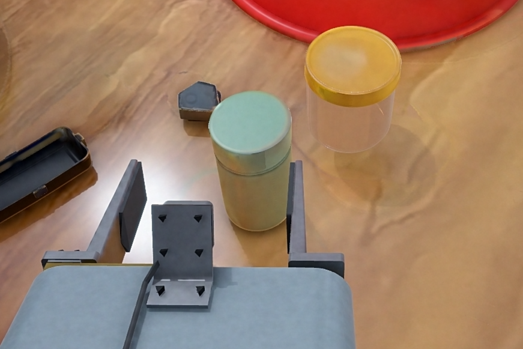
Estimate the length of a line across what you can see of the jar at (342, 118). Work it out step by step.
Actual size ≈ 7.9 cm
Edges: (306, 115), (390, 123)
Size in pixels = √((390 − 306)² + (123 − 115)²) = 84 px
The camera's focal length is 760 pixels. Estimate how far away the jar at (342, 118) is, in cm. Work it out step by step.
Depth = focal length × actual size / size in pixels = 760 × 7.9 / 84 = 71.5 cm
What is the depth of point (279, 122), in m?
0.59
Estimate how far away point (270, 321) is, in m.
0.33
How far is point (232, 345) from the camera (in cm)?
31.5
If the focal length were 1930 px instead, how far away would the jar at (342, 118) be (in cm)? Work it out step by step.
Depth = focal length × actual size / size in pixels = 1930 × 7.9 / 84 = 181.5 cm
